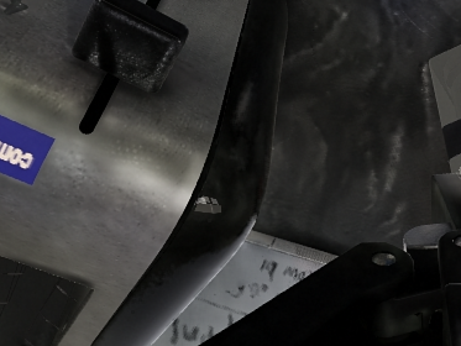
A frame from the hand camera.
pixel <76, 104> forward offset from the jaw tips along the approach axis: 0.021 meters.
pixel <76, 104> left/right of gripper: Left.
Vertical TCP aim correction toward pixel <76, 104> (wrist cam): Up.
